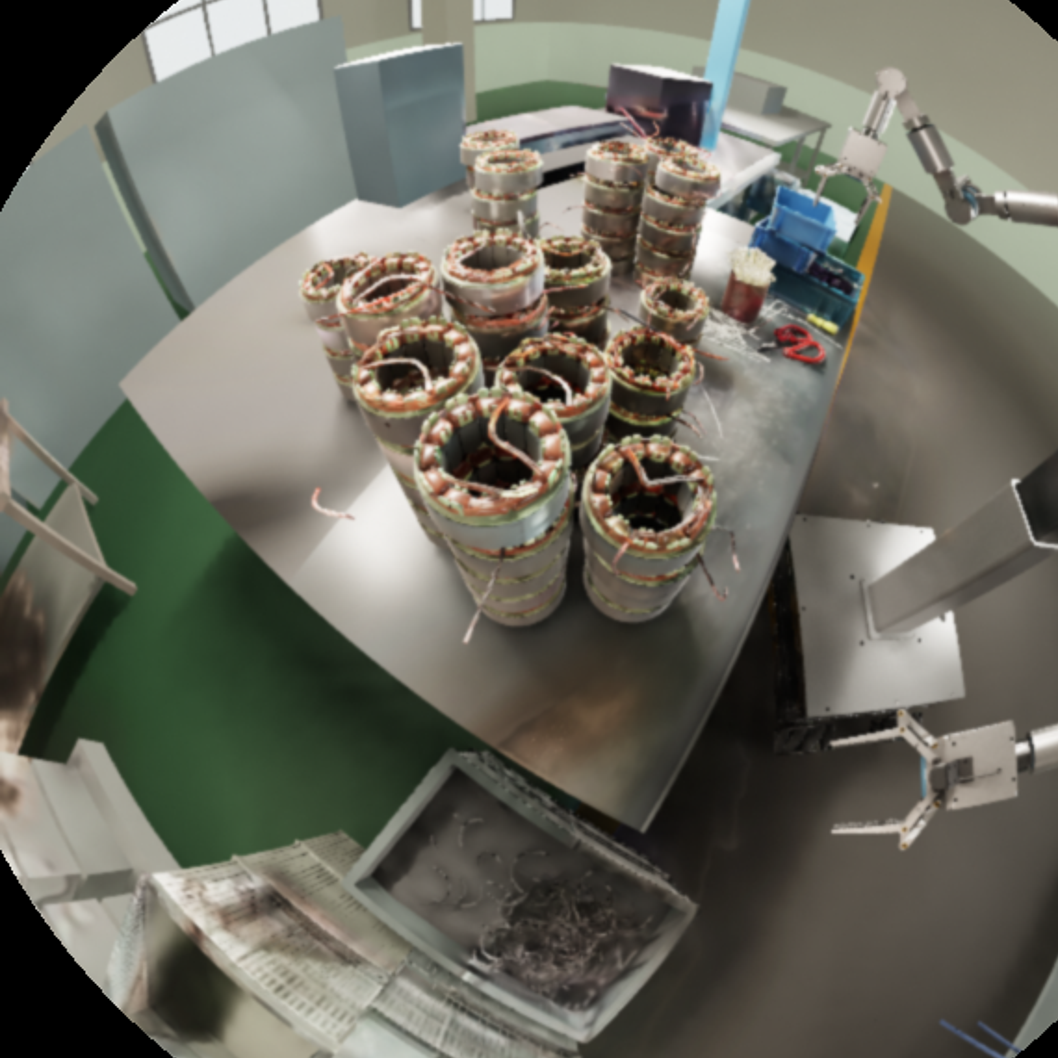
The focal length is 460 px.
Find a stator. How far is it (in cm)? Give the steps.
Location: (645, 463)
Edge pixels: (654, 436), (660, 575)
Apparent size = sqrt((660 - 654)**2 + (575 - 436)**2) = 139 px
True size ~ 12.6 cm
Distance from the camera = focal length * true size / apparent size = 460 * 12.6 / 139 = 41.7 cm
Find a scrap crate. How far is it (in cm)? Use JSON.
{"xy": [496, 839], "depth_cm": 76.0}
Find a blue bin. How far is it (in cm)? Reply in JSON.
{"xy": [786, 218], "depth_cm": 74.9}
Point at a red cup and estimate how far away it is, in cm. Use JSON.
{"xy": [743, 294], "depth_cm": 80.9}
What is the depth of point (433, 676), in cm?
52.0
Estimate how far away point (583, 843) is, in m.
0.71
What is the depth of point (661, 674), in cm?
54.5
